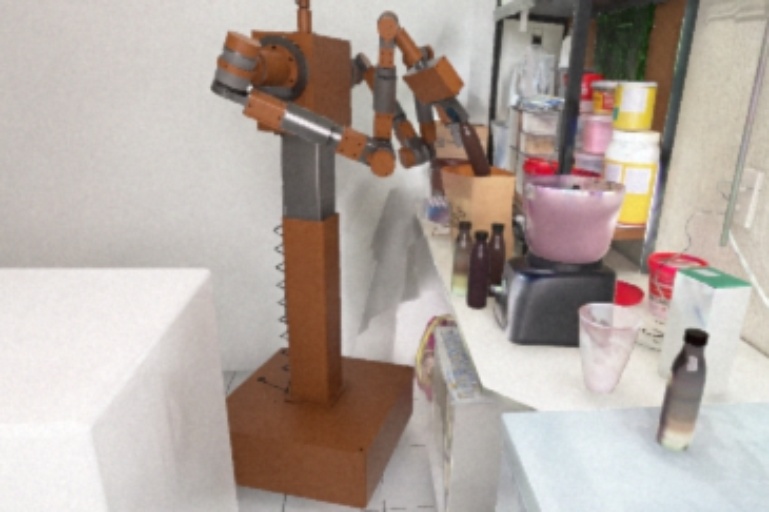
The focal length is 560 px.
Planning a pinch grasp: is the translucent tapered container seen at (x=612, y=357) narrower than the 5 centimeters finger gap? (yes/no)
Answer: no
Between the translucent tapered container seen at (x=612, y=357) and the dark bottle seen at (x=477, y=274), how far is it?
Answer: 42.4 centimeters
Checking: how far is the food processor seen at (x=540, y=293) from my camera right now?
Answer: 108.1 centimeters
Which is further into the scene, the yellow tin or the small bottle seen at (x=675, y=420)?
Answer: the yellow tin
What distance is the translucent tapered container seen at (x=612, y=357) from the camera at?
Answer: 90.1 centimeters
